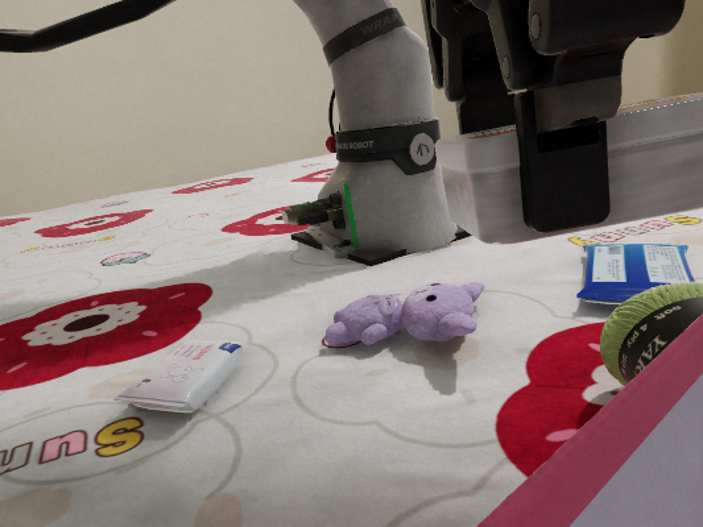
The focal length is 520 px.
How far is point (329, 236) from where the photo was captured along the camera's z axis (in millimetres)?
670

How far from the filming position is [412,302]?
379 millimetres

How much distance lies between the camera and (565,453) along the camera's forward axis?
85mm

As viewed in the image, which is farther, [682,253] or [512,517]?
[682,253]

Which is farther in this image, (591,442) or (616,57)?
(616,57)

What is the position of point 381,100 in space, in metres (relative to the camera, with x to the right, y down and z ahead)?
(0.032, -0.172, 0.547)

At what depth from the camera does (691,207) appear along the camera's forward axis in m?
0.149

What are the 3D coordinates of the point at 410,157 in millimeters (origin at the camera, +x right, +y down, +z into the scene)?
(64, -115, 561)

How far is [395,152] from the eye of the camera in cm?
55.8

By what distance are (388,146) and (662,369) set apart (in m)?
0.471

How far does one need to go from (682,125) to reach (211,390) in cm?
29.6

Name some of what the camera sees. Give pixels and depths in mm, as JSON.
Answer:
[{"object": "small white wipes pack", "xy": [205, 362], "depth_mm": 350}, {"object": "purple plush toy", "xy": [381, 319], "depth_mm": 381}]

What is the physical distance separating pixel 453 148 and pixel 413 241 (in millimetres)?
419

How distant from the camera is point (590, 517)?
9.0 cm

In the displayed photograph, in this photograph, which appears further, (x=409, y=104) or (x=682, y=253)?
(x=409, y=104)

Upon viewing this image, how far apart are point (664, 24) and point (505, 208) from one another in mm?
56

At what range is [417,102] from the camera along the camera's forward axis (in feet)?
1.827

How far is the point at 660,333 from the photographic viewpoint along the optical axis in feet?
0.786
